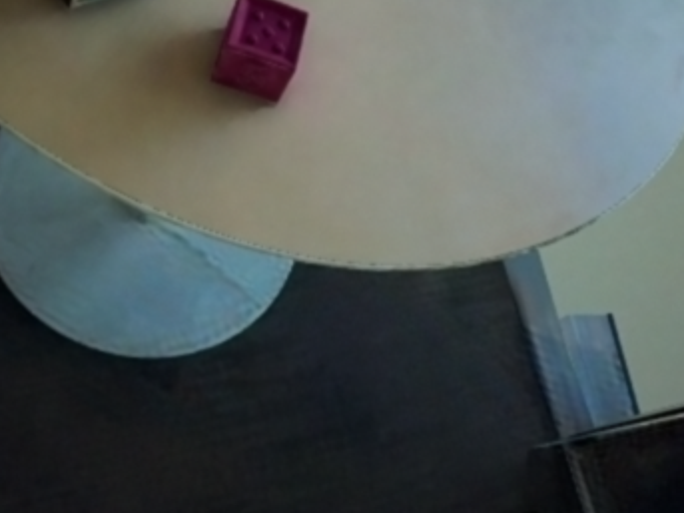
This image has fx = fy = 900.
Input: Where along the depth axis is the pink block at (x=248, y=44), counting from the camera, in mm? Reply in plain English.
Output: By my estimate, the pink block at (x=248, y=44) is 662 mm from the camera.
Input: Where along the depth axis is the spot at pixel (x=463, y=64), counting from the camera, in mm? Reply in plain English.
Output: Measured from the camera, the spot at pixel (x=463, y=64) is 796 mm away.
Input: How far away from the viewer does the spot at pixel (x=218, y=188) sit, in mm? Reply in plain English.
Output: The spot at pixel (x=218, y=188) lies at roughly 673 mm from the camera.
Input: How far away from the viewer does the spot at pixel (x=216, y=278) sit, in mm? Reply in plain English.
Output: The spot at pixel (x=216, y=278) is at a depth of 1777 mm.
